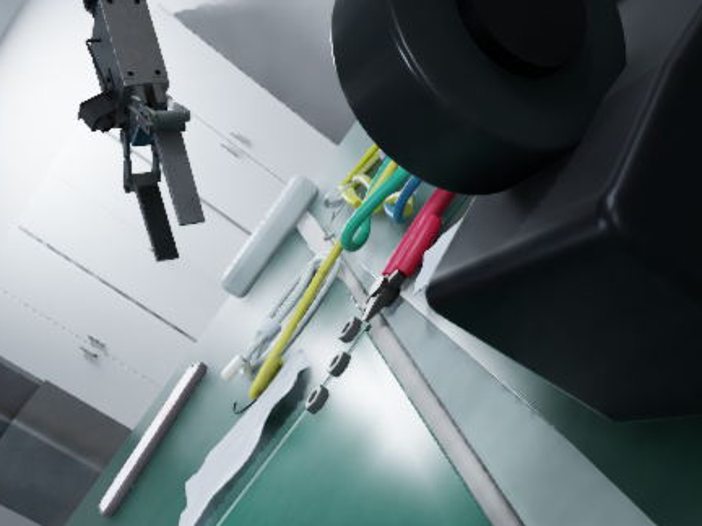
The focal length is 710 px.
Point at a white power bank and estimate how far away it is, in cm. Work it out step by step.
Location: (244, 273)
Edge pixels: (229, 292), (309, 180)
Size in pixels = sqrt((309 - 229)**2 + (292 - 180)**2) = 138 px
True size ~ 14.8 cm
Distance = focal length * true size / size in pixels = 710 * 14.8 / 138 = 76.1 cm
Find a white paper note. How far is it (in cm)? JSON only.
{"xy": [218, 457], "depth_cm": 40.9}
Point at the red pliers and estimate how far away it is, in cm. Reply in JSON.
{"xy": [382, 288], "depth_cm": 31.6}
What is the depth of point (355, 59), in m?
0.10
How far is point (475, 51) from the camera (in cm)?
10.0
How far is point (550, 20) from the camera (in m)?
0.10
